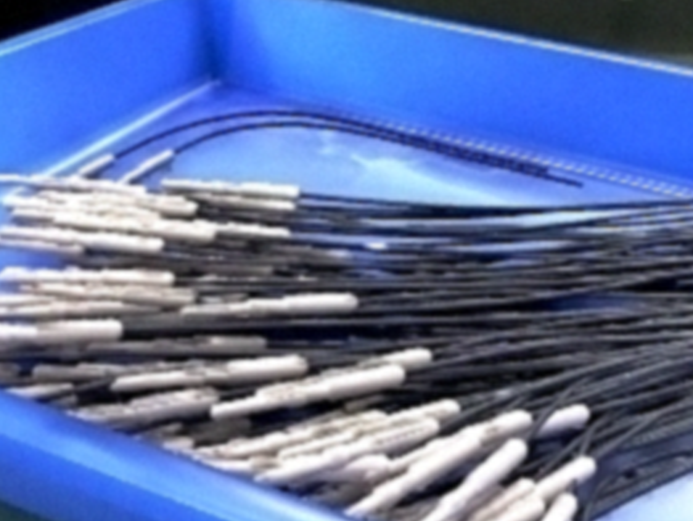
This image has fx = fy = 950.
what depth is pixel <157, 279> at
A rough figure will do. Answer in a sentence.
The estimated depth of pixel <157, 279> from the camera is 24 centimetres.

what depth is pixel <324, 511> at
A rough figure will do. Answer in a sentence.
The estimated depth of pixel <324, 511> from the camera is 15 centimetres.

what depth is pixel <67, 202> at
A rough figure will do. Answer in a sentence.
The estimated depth of pixel <67, 202> from the camera is 27 centimetres.

